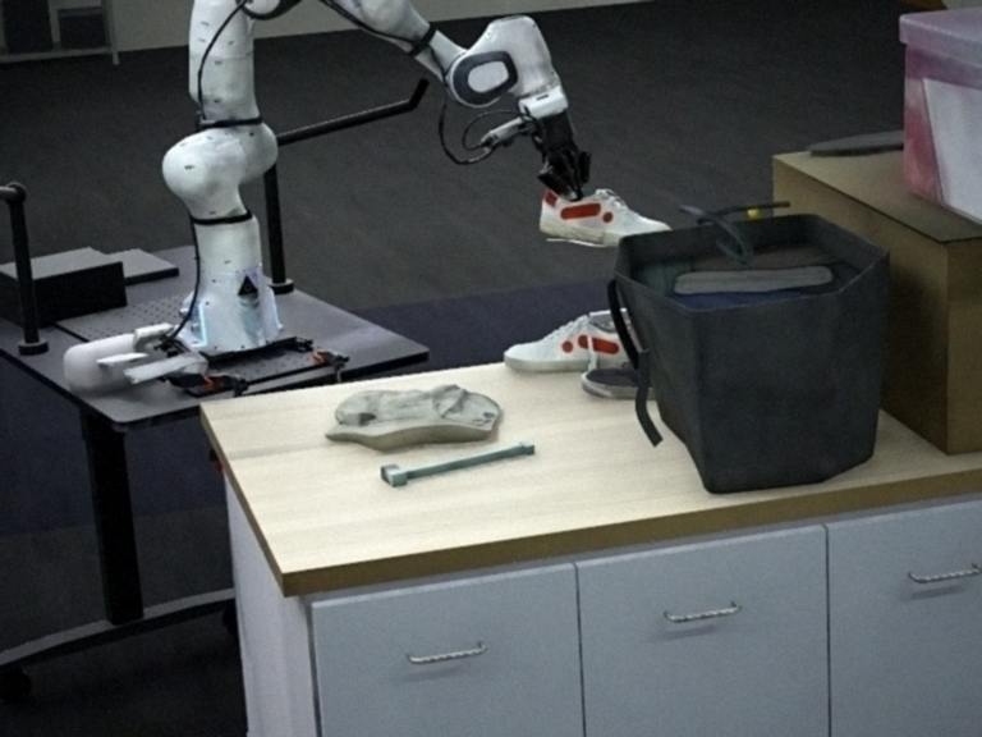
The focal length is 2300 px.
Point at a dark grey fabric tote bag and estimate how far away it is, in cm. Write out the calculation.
Pixel: (761, 315)
Edges: (625, 350), (885, 344)
Span in the image = sqrt((885 - 625)**2 + (350 - 344)**2) = 260 px
True span ~ 38.0 cm
Depth = focal length * true span / span in the image = 2300 * 38.0 / 260 = 336.2 cm
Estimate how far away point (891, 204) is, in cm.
351.7
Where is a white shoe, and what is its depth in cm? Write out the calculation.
Pixel: (599, 220)
Edges: (541, 216), (648, 219)
Span in the image = sqrt((648 - 541)**2 + (219 - 216)**2) = 107 px
True span ~ 18.9 cm
Depth = focal length * true span / span in the image = 2300 * 18.9 / 107 = 406.3 cm
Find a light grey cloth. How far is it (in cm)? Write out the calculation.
Pixel: (427, 410)
Edges: (338, 423), (499, 411)
Span in the image = sqrt((499 - 338)**2 + (423 - 411)**2) = 161 px
True span ~ 25.8 cm
Depth = focal length * true span / span in the image = 2300 * 25.8 / 161 = 368.6 cm
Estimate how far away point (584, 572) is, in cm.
319.2
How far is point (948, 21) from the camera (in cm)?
340.4
